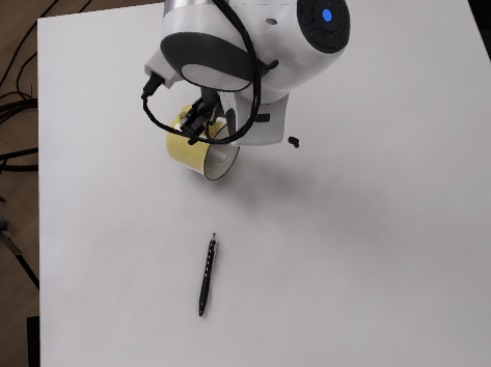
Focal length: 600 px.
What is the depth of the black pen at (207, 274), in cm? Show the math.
Physical size ≈ 13.4 cm
Edges: (200, 317), (215, 236)
Apparent size = √((215 - 200)² + (317 - 236)²) = 82 px
Distance from the camera = focal length · physical size / apparent size = 600 · 13.4 / 82 = 98.0 cm
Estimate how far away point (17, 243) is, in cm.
177.7
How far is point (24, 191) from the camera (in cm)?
184.3
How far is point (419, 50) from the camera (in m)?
1.06
